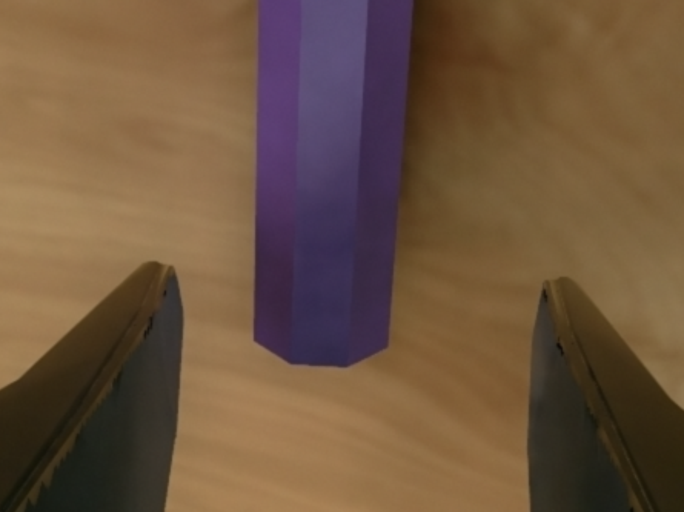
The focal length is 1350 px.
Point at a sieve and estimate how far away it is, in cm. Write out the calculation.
Pixel: (326, 216)
Edges: (256, 160), (401, 162)
Size in pixels = sqrt((401 - 256)**2 + (162 - 160)**2) = 145 px
Physical size ~ 1.6 cm
Distance from the camera = focal length * physical size / size in pixels = 1350 * 1.6 / 145 = 14.9 cm
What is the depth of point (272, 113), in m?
0.144
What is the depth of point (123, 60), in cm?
16.5
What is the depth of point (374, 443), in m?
0.193
